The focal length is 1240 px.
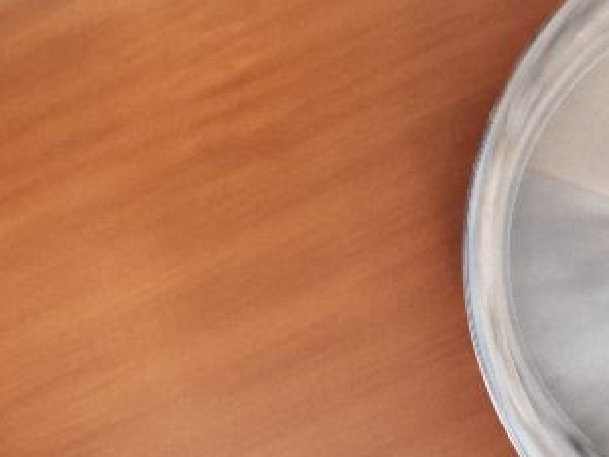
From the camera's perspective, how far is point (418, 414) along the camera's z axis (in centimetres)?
19.2

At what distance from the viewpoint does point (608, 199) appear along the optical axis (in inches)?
7.54

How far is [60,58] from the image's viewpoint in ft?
0.633

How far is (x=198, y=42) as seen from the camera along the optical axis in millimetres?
193

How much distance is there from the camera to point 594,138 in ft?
0.628

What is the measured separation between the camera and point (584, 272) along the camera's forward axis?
0.627 ft

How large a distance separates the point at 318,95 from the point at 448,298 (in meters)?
0.037

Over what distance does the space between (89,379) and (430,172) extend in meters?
0.062

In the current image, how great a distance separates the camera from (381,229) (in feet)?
0.632

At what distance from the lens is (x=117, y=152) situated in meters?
0.193

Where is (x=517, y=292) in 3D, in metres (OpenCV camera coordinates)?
(0.032, 0.010, 0.191)

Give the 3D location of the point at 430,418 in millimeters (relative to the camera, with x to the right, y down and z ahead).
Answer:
(19, 29, 192)

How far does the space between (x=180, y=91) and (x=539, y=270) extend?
6.1 cm

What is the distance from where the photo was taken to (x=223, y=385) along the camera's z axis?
192 mm

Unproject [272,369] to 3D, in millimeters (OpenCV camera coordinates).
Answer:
(-5, 22, 192)
